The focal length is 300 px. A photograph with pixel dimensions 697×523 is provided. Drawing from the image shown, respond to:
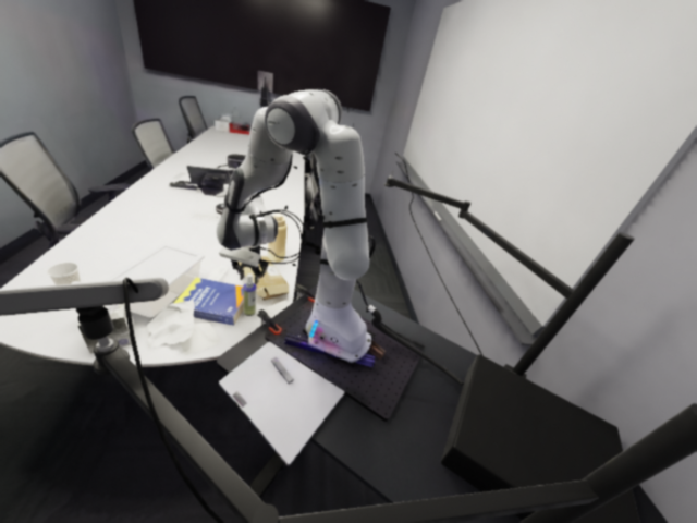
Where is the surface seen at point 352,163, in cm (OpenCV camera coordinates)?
(0.8, -21.6, 65.8)

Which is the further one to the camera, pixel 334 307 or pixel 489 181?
pixel 489 181

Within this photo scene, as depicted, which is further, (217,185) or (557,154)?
(217,185)

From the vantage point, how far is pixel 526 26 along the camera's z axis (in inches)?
55.93

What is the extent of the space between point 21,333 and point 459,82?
8.485ft

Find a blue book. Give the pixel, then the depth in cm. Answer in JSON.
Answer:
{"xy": [212, 303], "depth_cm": 118.5}

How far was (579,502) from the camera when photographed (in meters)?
0.417

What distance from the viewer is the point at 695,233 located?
2.450 feet

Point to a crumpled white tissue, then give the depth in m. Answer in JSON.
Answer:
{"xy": [179, 323], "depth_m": 1.087}

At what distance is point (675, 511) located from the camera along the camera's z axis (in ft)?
2.382

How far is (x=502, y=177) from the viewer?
4.836 ft

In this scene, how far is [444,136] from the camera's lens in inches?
85.41

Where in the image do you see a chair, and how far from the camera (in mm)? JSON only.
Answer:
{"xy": [44, 179], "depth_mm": 1774}

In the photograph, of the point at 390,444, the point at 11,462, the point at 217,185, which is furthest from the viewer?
the point at 217,185

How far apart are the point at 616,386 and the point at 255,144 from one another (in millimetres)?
1227

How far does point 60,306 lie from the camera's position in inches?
14.30

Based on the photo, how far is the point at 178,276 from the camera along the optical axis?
46.06 inches

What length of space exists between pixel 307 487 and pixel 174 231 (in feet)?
4.772

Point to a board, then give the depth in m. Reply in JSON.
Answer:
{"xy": [276, 380], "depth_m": 0.842}

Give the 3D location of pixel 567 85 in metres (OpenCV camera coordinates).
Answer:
(0.848, -0.680, 1.147)

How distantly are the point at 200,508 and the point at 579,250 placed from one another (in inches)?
70.75

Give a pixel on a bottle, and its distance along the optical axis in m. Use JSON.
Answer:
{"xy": [248, 302], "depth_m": 1.179}
